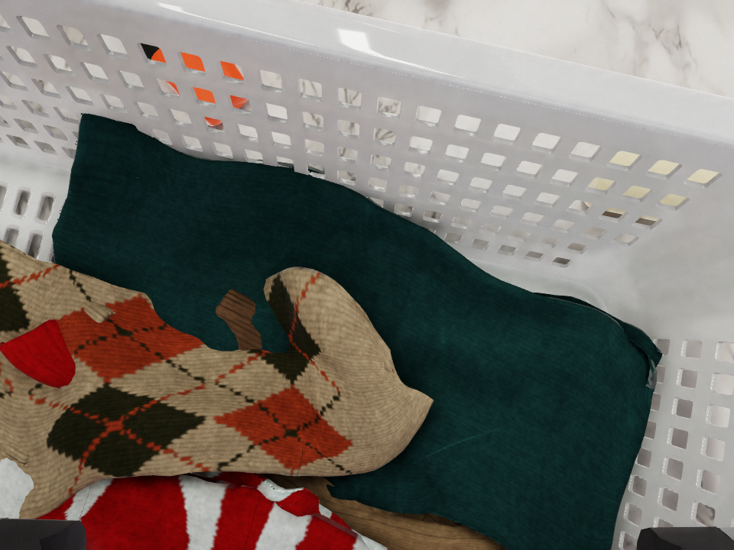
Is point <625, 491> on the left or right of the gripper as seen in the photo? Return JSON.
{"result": "right"}
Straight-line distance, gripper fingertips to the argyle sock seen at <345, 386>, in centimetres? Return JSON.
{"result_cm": 11.3}
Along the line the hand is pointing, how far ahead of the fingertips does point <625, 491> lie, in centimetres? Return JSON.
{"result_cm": 11.3}
